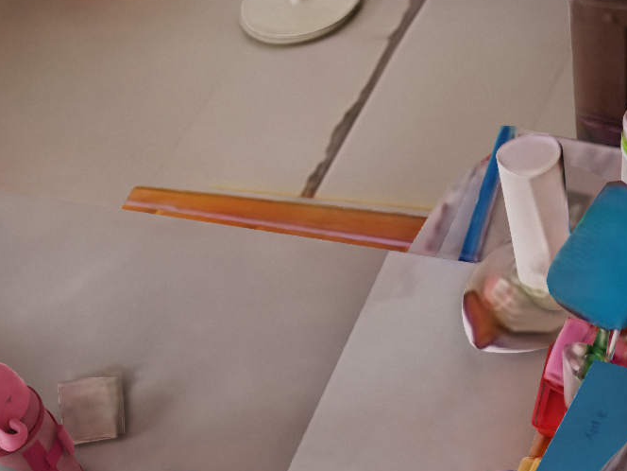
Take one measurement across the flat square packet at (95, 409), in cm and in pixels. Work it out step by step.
True size ≈ 7.3 cm
Opposite edges: (60, 412), (123, 407)
Size in pixels = √((123 - 60)² + (412 - 407)²) = 63 px
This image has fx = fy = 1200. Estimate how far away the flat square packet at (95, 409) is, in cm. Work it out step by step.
Distance = focal length · true size / size in pixels = 1200 · 7.3 / 63 = 139.0 cm
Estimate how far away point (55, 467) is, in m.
1.282
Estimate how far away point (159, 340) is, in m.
1.466
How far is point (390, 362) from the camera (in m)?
1.342
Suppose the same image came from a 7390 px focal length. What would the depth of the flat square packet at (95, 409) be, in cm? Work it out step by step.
Distance = focal length · true size / size in pixels = 7390 · 7.3 / 63 = 856.3 cm
